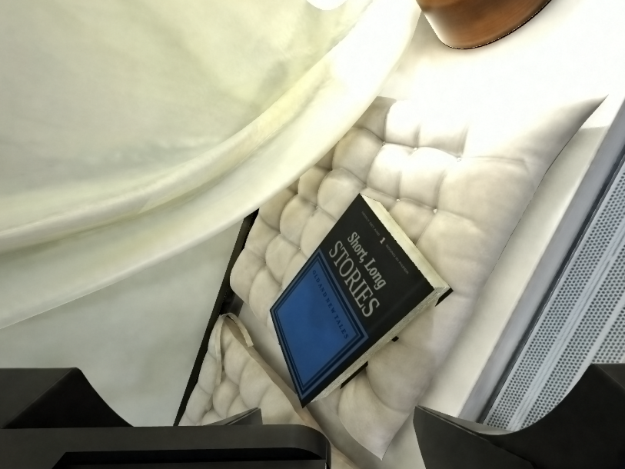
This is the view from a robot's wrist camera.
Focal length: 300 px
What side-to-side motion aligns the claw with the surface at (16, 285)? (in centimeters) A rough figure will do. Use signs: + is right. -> -21
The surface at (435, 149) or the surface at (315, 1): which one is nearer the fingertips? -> surface at (435, 149)
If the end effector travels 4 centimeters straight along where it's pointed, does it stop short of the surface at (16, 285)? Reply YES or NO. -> YES.
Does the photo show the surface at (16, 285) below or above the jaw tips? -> Above.
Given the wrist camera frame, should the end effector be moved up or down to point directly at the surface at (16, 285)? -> up
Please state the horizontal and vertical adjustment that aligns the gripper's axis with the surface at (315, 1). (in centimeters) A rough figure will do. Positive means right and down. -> [-2, -26]
